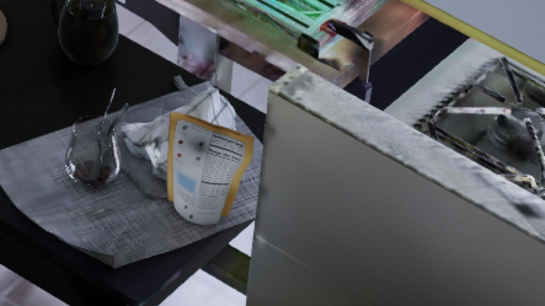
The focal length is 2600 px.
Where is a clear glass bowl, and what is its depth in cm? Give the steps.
Pixel: (86, 171)
Opposite edges: (92, 115), (92, 186)
Apparent span = 186 - 115 = 71 px
Actual span ≈ 11.7 cm
Depth = focal length · actual span / apparent span = 2600 · 11.7 / 71 = 428.5 cm
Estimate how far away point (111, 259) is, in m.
4.150
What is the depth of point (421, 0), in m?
3.400
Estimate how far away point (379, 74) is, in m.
5.386
